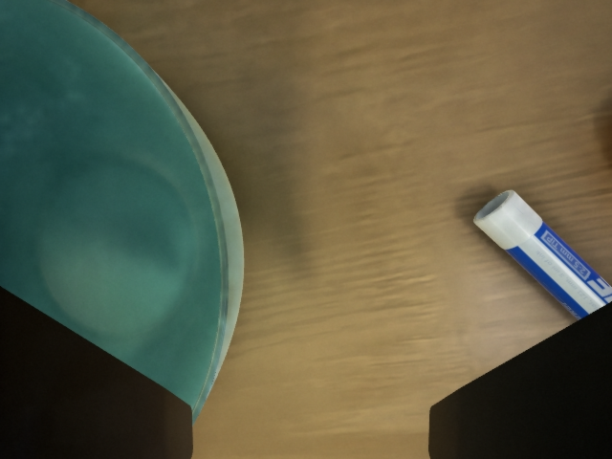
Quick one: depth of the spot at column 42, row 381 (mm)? around 35 millimetres
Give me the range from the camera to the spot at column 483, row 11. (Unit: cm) around 13.8 centimetres
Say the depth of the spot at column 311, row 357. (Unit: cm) around 15.7 centimetres
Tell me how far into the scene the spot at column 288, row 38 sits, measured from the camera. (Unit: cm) around 15.0 centimetres
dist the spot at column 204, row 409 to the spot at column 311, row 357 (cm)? around 6.2 centimetres
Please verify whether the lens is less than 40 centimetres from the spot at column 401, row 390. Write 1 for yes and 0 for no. 1
